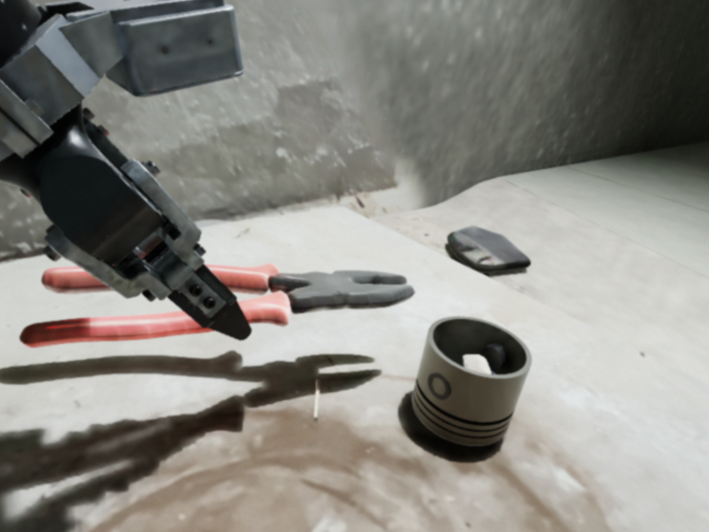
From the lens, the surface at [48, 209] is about 0.15 meters away.
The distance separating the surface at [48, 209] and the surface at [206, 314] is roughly 0.09 meters.
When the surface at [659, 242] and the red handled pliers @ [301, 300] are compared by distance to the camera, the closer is the red handled pliers @ [301, 300].
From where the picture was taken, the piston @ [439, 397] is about 0.29 meters away.
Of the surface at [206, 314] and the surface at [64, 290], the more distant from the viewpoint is the surface at [64, 290].
